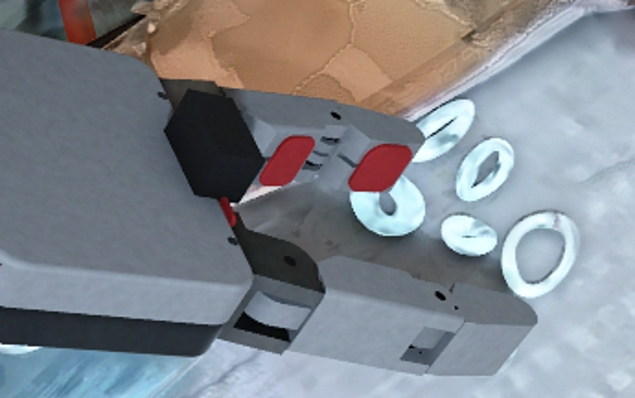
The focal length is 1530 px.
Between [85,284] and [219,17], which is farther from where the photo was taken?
[219,17]

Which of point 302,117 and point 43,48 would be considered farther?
point 302,117

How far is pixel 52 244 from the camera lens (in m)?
0.554

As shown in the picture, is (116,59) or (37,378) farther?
(37,378)

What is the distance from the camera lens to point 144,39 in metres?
0.872

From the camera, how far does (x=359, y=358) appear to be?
658mm

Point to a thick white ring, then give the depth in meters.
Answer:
(370, 214), 0.798 meters

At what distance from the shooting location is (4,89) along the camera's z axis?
61.2cm

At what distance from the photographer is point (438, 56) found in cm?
85.3

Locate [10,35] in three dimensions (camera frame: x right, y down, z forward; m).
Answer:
(-0.126, -0.067, 0.644)

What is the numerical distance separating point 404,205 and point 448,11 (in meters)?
0.126

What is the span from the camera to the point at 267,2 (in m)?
0.879

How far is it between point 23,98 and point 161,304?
0.103 meters

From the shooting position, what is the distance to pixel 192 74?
0.855 metres

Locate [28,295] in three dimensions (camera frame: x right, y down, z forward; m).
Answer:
(-0.102, 0.034, 0.548)

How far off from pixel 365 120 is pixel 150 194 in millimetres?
177

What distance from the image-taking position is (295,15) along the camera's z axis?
0.874 meters

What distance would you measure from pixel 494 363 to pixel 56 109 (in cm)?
22.9
